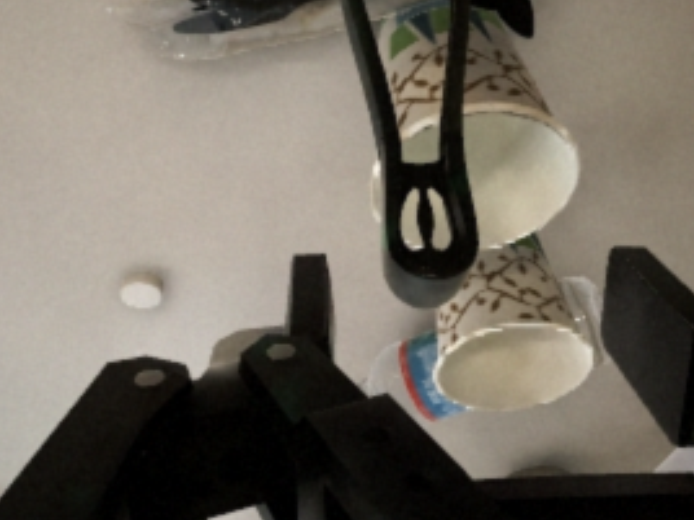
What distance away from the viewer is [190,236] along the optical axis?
20.97 inches

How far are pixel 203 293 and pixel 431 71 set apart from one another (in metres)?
0.286

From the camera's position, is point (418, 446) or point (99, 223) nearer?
point (418, 446)

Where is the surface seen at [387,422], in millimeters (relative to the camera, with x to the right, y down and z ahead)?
(5, 19, 97)

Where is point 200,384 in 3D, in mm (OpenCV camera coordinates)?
(-22, 18, 123)

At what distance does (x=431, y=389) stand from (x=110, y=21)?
327mm

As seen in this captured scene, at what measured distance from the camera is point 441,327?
1.551 ft

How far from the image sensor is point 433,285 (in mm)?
213

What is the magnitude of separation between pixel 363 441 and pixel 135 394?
0.113ft

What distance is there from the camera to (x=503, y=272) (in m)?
0.464

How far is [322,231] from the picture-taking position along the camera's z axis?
53.6 cm

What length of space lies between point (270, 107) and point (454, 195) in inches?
9.95

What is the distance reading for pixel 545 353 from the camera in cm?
50.6

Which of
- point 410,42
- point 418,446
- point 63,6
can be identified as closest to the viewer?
point 418,446

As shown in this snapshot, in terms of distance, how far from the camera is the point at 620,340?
16.2 centimetres

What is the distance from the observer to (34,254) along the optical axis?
0.537 meters
